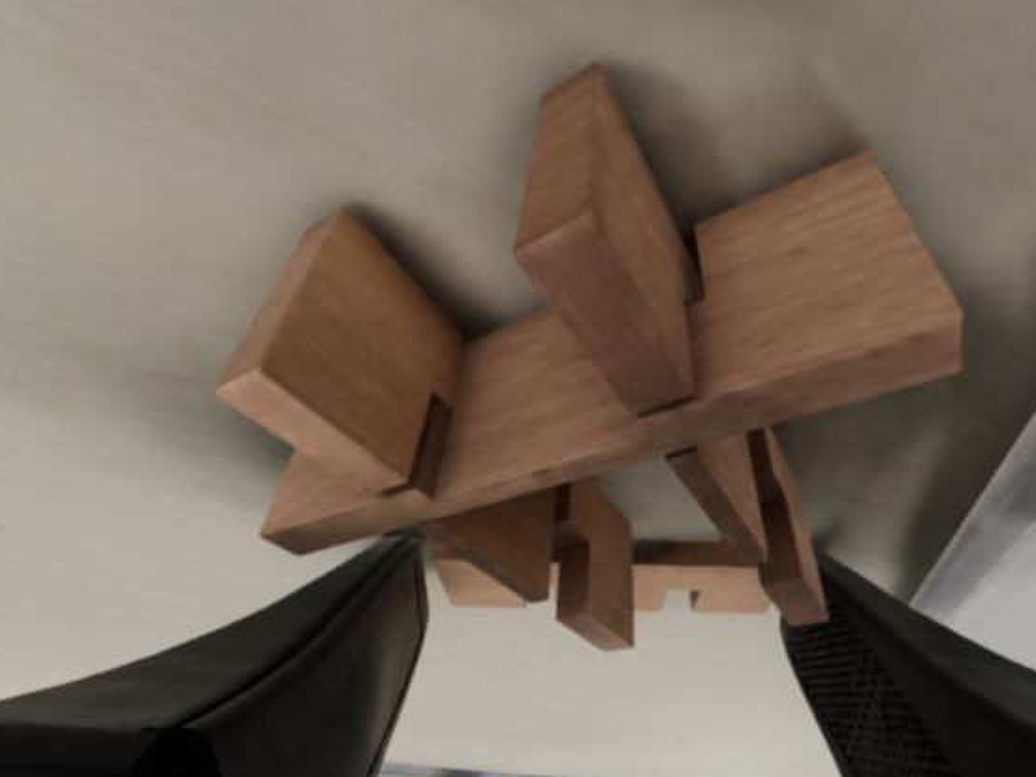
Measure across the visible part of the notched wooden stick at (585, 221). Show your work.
Actual span ~ 2.5 cm
Endpoints: (537, 118), (670, 402)
Span in pixels = sqrt((670 - 537)**2 + (402 - 118)**2) = 314 px
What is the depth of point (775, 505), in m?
0.08
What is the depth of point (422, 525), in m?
0.06
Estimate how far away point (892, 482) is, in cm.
9.9
